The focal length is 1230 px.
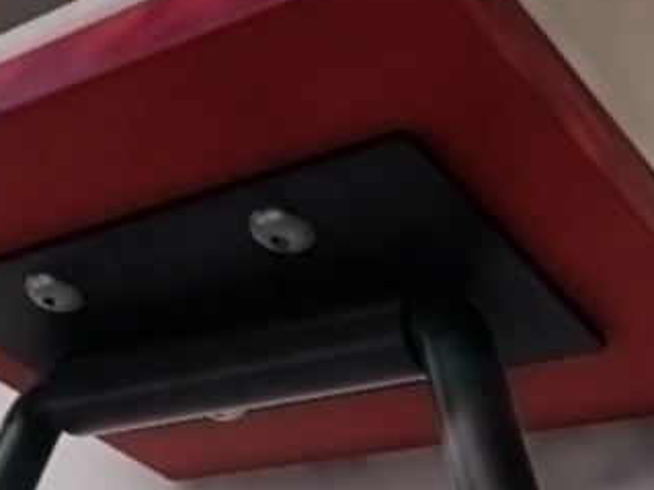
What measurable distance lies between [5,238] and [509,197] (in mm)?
68

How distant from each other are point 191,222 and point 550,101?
0.047 m

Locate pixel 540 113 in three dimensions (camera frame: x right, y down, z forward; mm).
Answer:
(21, -13, 120)

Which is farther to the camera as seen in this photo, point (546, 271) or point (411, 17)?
point (546, 271)

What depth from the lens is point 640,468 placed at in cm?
16.7

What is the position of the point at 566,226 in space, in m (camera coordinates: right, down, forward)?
(0.027, -0.002, 0.135)

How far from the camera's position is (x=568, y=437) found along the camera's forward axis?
0.581ft

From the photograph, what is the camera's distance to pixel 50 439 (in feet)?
0.594

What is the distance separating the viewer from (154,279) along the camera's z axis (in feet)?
0.522

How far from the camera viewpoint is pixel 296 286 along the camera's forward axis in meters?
0.154

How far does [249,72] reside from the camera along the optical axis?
0.406 feet

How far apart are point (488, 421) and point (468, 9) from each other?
42 millimetres

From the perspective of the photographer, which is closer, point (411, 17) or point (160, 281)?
point (411, 17)

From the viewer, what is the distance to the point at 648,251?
5.36 inches

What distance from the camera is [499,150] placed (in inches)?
4.97

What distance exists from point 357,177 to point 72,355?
64 mm
